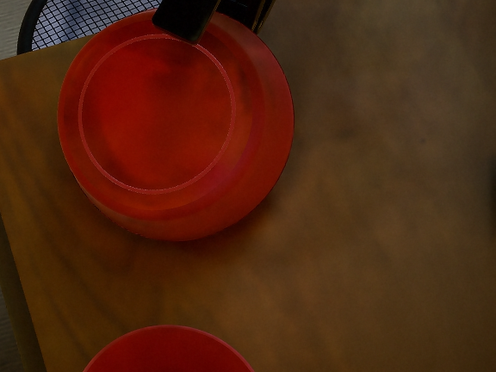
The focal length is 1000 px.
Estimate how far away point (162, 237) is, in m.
0.49
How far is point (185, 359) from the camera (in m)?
0.42
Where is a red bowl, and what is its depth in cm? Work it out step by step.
Location: (182, 173)
Edge pixels: (72, 174), (282, 69)
Size in the image = sqrt((282 - 72)^2 + (174 - 69)^2) = 235 px
Actual size ≈ 11.4 cm
Distance = focal length * actual size / size in the image = 1000 * 11.4 / 235 = 48.5 cm
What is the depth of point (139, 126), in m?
0.46
